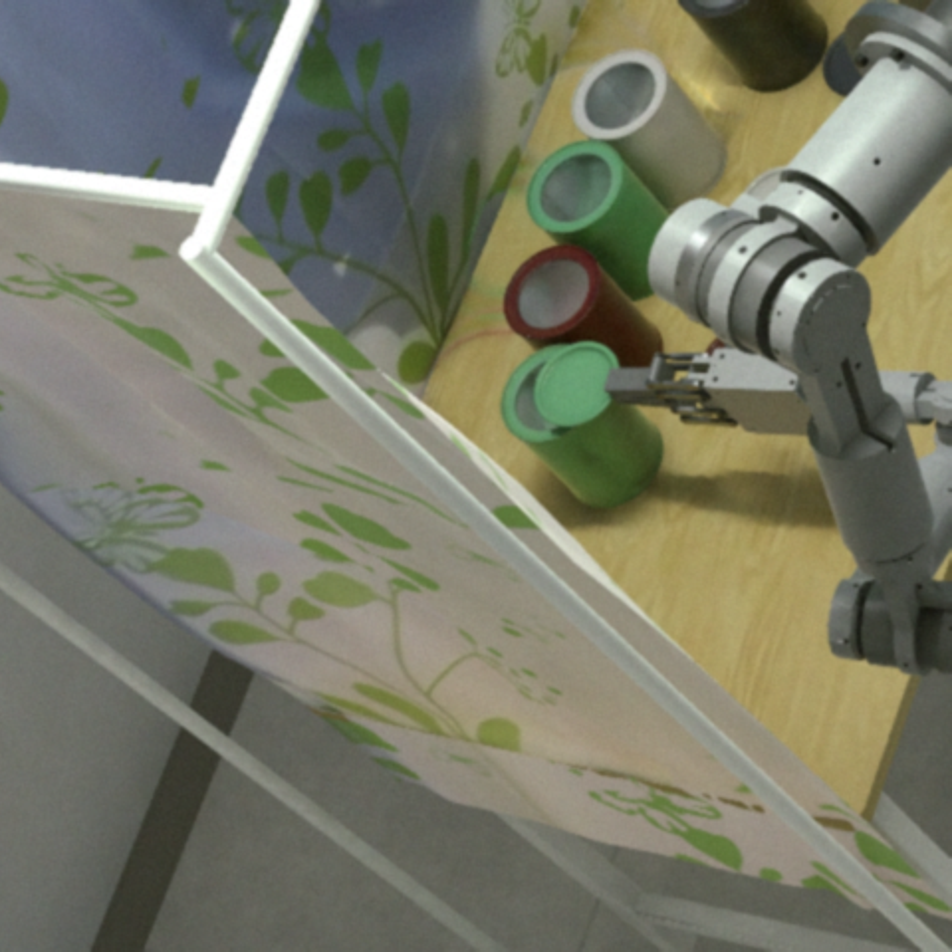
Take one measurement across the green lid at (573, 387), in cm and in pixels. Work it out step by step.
Physical size ~ 8.7 cm
Endpoints: (543, 418), (610, 351)
Size in the image = sqrt((610 - 543)**2 + (418 - 351)**2) = 95 px
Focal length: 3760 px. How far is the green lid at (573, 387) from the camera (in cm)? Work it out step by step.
Distance = focal length * physical size / size in the image = 3760 * 8.7 / 95 = 344.3 cm
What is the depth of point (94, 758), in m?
4.48
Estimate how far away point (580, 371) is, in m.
3.48
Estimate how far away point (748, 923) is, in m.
4.00
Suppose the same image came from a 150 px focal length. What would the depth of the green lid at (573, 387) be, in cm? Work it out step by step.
Distance = focal length * physical size / size in the image = 150 * 8.7 / 95 = 13.7 cm
